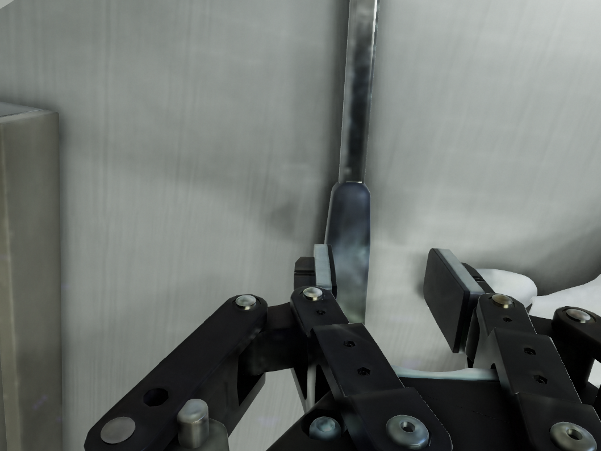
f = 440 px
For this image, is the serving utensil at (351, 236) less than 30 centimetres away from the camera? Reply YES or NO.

YES.

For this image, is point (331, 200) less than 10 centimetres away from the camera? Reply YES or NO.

NO.

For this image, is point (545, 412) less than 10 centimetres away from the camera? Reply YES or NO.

YES.

